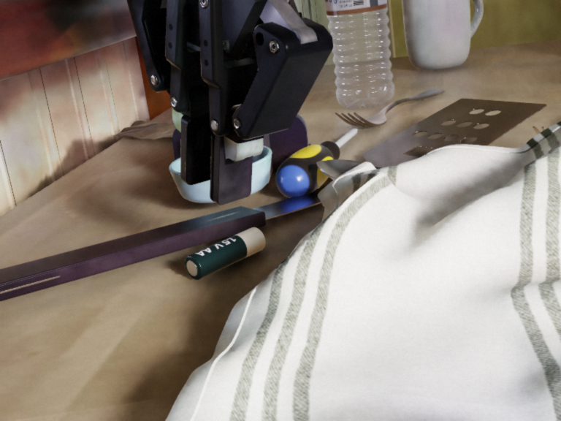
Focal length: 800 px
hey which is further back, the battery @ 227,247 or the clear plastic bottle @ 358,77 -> the clear plastic bottle
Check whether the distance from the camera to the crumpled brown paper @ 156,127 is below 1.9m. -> yes
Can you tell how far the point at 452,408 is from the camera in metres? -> 0.265m
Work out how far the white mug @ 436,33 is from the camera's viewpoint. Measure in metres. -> 0.965m
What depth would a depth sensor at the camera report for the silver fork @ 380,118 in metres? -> 0.743m
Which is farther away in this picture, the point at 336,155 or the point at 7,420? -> the point at 336,155
